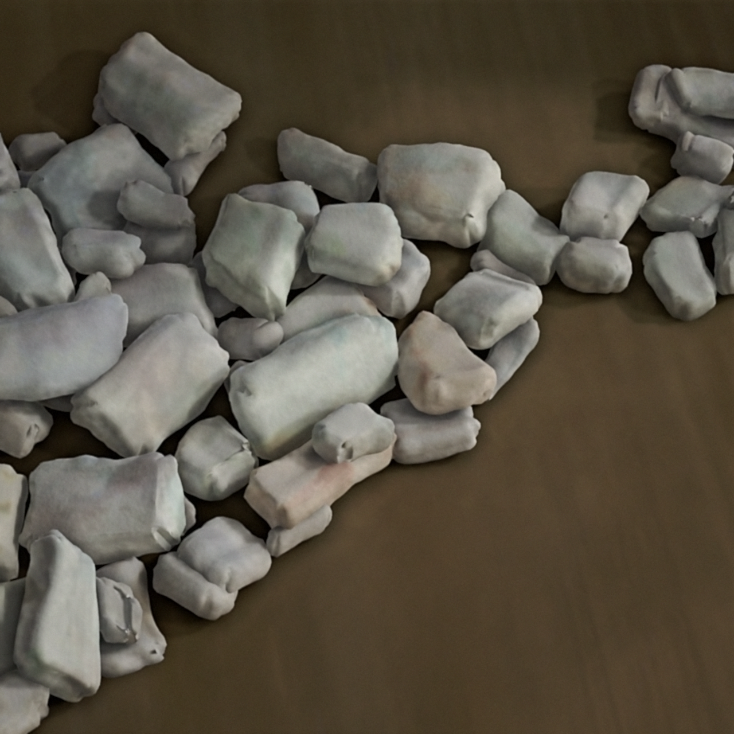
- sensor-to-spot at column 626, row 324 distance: 593 millimeters.
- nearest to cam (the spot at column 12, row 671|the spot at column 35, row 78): The spot at column 12, row 671.
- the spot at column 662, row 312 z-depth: 595 millimeters.
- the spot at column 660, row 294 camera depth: 591 millimeters.
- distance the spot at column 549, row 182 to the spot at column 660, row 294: 40 millimeters.
